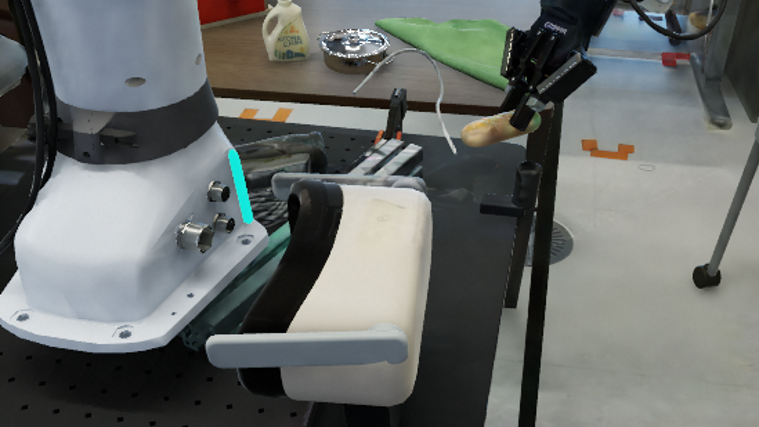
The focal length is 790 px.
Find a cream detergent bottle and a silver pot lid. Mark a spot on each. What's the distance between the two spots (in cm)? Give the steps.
Cream detergent bottle: at (292, 31), depth ~ 112.3 cm
Silver pot lid: at (355, 39), depth ~ 112.4 cm
Gap across the image ~ 9.1 cm
Depth gap = 112.4 - 112.3 = 0.1 cm
Distance = sqrt(gap across the image**2 + depth gap**2) = sqrt(9.1**2 + 0.1**2) = 9.1 cm
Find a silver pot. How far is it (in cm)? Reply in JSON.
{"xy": [372, 61], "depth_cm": 111.6}
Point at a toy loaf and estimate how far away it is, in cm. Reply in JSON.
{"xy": [481, 134], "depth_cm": 86.6}
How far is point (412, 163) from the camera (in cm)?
84.1
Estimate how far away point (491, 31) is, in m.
1.220
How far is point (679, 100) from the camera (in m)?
2.663
